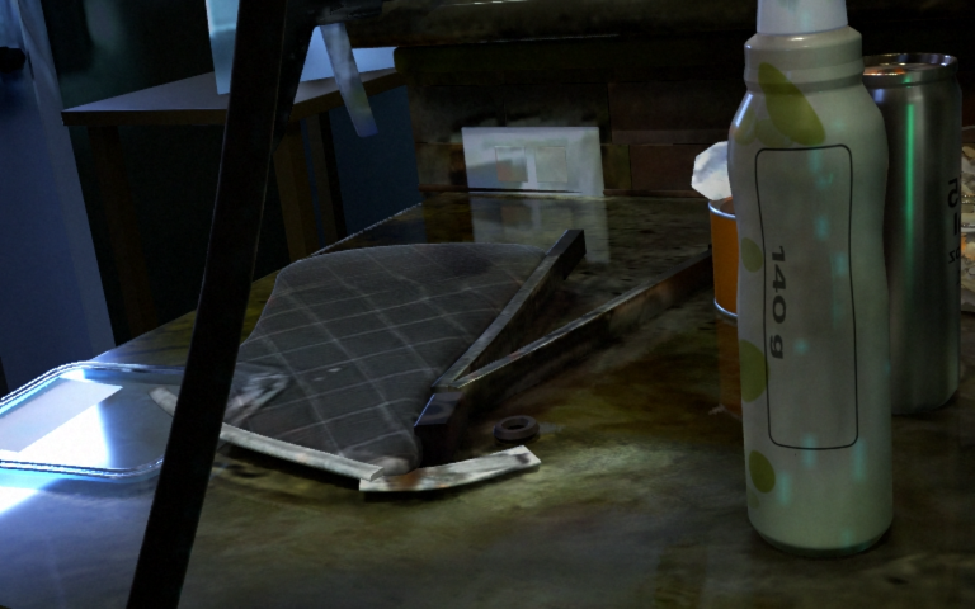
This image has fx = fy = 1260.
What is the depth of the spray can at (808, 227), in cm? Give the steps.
Real span ≈ 18.2 cm
Opposite edges: (806, 34), (813, 556)
Span in pixels = √((813 − 806)² + (556 − 34)²) = 522 px
Depth = focal length × real span / span in pixels = 1260 × 18.2 / 522 = 43.9 cm
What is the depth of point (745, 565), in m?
0.453
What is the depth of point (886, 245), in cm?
52.9
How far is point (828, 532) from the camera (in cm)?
44.3
